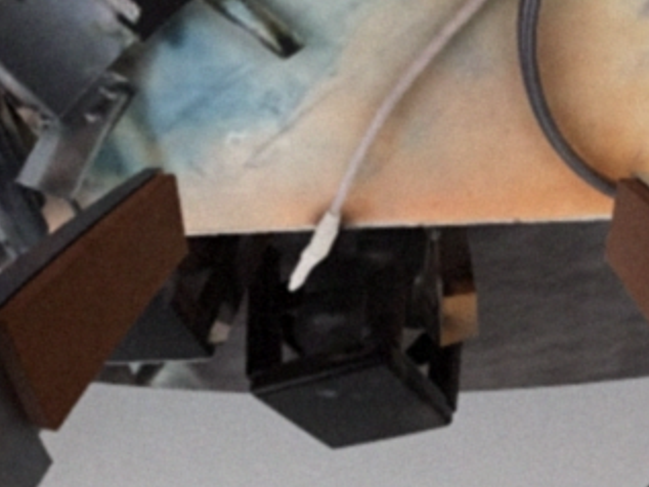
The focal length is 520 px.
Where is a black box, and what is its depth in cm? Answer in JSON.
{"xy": [336, 406], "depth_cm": 99.8}
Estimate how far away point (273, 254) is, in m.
1.22
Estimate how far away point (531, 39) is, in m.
0.14
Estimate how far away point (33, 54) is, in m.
0.13
